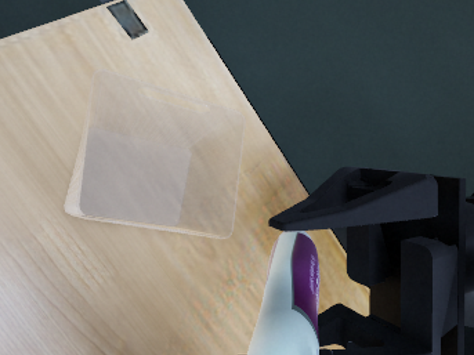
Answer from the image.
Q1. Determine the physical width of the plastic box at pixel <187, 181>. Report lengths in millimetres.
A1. 110 mm.

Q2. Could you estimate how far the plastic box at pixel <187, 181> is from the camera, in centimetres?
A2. 37.2 cm.

